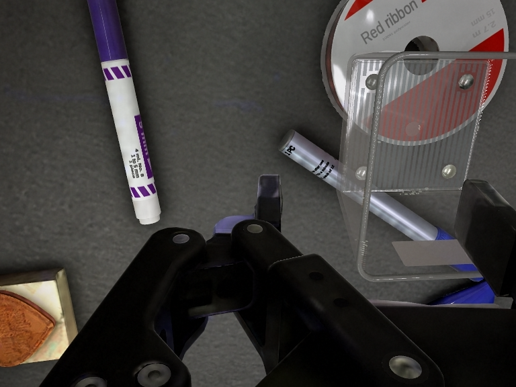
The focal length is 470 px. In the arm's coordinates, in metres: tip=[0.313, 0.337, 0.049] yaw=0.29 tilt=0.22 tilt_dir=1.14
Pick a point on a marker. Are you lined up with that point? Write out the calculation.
Marker: at (321, 169)
Spot straight below the gripper: (307, 148)
Offset right in the image ≈ 0.009 m
Offset up in the image ≈ -0.013 m
Image right, in the arm's axes = (cos(yaw), sin(yaw)) = (cos(0.29), sin(0.29)) = (0.958, 0.286)
Image up, in the arm's axes = (-sin(yaw), cos(yaw)) = (-0.286, 0.958)
Move = offset right * image right + offset up * image up = 0.009 * (0.958, 0.286) + (-0.013) * (-0.286, 0.958) = (0.012, -0.010) m
New position = tip + move = (0.313, 0.337) + (0.012, -0.010) = (0.325, 0.327) m
Distance to move = sqrt(0.012^2 + (-0.010)^2) = 0.016 m
Lined up (within 0.02 m)? 0.016 < 0.02, so yes
